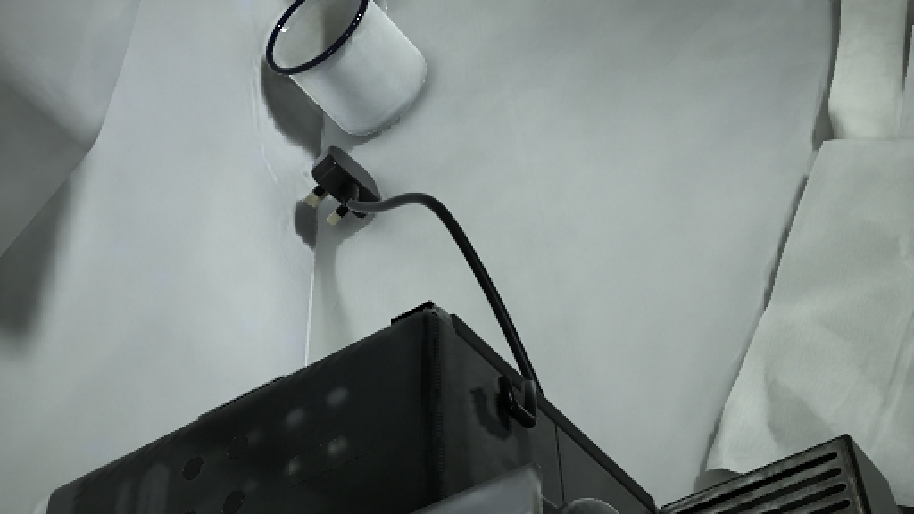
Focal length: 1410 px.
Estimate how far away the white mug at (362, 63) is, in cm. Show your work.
Physical size ≈ 11.7 cm
Opposite edges: (291, 5), (410, 103)
Apparent size = √((410 - 291)² + (103 - 5)²) = 154 px
Distance from the camera = focal length · physical size / apparent size = 1410 · 11.7 / 154 = 107.1 cm
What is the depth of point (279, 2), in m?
1.11
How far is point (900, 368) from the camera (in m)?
0.66
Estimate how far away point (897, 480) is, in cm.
62.0
